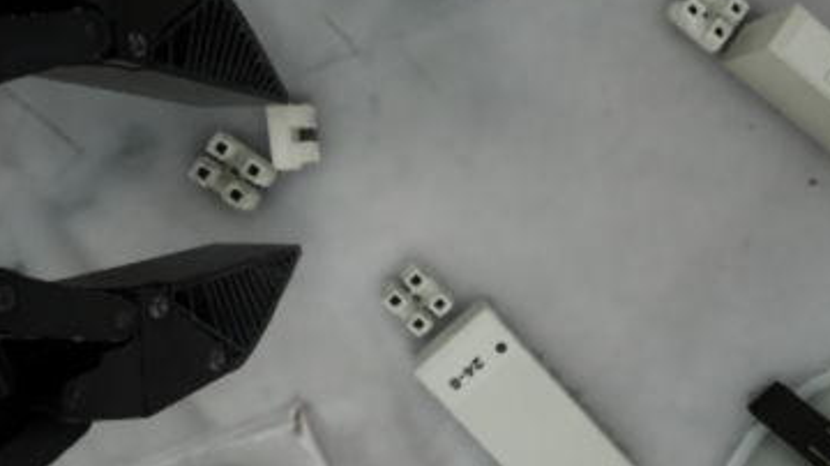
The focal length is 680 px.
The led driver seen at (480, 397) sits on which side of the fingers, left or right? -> right
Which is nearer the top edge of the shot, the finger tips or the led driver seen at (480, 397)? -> the finger tips
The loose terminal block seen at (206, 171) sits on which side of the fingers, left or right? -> left
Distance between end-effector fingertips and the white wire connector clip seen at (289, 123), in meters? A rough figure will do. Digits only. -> 0.04
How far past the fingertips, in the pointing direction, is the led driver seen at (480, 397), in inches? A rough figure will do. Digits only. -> 2
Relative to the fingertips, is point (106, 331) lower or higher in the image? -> lower
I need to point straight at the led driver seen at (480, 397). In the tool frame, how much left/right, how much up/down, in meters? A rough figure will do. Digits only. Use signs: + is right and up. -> 0.06, -0.08
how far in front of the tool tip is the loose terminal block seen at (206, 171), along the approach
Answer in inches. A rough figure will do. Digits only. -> 1
